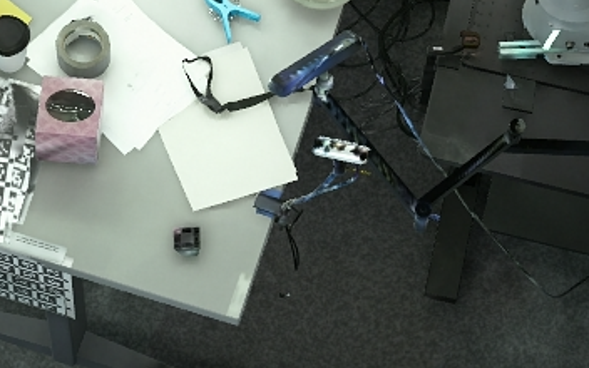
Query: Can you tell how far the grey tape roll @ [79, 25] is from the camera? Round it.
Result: roughly 4.4m
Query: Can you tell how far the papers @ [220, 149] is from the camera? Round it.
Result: roughly 4.4m
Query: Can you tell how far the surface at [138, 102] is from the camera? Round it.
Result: roughly 4.4m
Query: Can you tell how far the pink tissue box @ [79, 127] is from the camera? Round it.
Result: roughly 4.3m
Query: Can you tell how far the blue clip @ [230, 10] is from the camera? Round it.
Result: roughly 4.5m
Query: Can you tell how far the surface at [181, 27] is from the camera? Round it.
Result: roughly 4.5m
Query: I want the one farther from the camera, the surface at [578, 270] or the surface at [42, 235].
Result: the surface at [578, 270]
